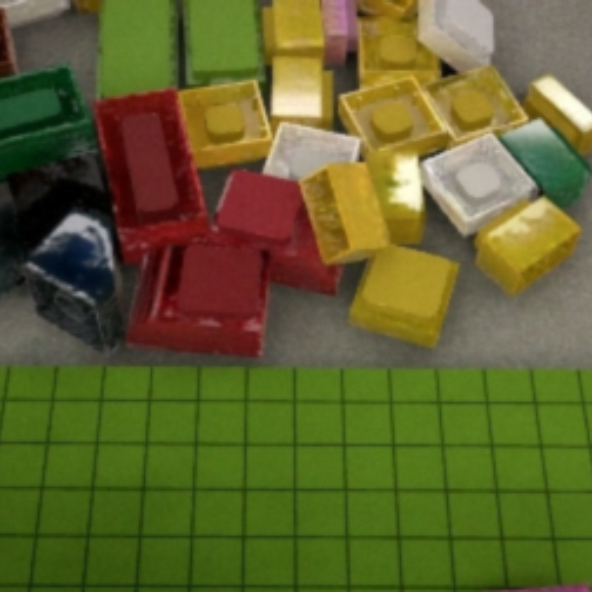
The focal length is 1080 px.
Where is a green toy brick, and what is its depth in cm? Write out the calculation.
Pixel: (550, 175)
Edges: (526, 124), (575, 201)
Apparent span = √((575 − 526)² + (201 − 124)²) = 91 px
Real span ≈ 3.5 cm
Depth = focal length × real span ÷ apparent span = 1080 × 3.5 ÷ 91 = 41.5 cm
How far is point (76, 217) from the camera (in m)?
0.368
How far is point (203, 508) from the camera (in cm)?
34.1
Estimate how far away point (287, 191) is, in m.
0.385
